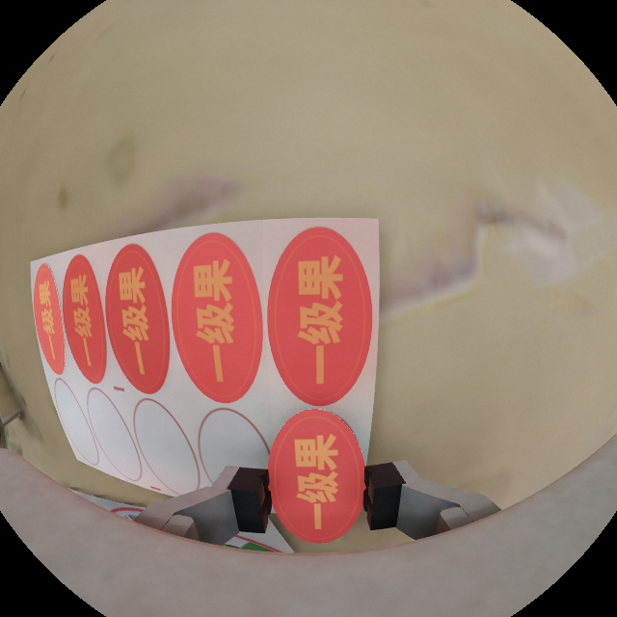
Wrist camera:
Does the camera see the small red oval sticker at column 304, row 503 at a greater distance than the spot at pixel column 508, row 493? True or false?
False
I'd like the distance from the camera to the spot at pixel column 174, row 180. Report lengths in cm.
Its depth is about 7.7 centimetres.
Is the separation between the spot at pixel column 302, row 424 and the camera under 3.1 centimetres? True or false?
False
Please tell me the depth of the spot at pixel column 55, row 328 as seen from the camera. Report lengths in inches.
3.3 inches from the camera.
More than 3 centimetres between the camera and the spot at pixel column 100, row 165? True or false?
True
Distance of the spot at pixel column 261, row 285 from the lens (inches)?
Estimated at 3.1 inches.
